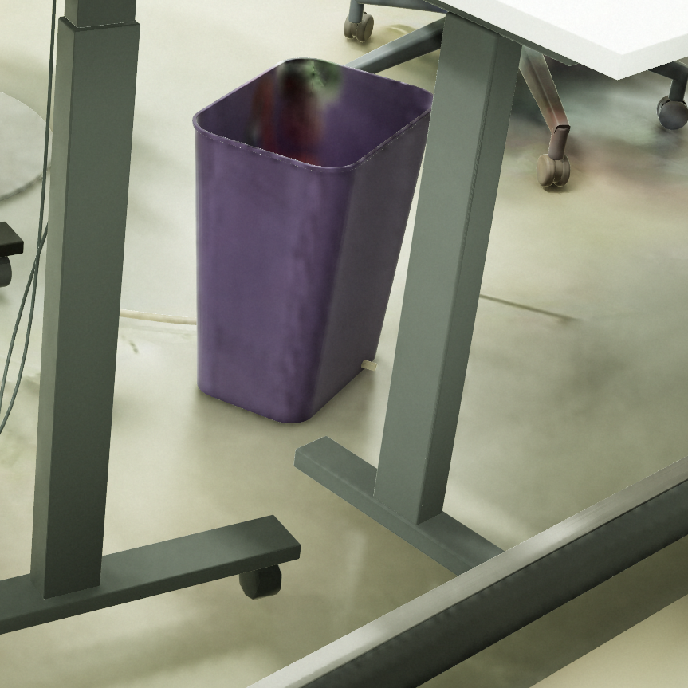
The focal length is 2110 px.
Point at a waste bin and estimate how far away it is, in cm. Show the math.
Pixel: (283, 137)
Endpoints: (242, 408), (326, 60)
Size in the image = √((326 − 242)² + (408 − 60)²) = 358 px
True size ≈ 51.0 cm
Depth = focal length × true size ÷ size in the image = 2110 × 51.0 ÷ 358 = 300.6 cm
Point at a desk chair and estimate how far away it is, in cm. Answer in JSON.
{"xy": [552, 169], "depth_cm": 358.5}
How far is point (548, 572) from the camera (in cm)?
253.4
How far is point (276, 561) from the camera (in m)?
2.492
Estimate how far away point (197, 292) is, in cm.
288.6
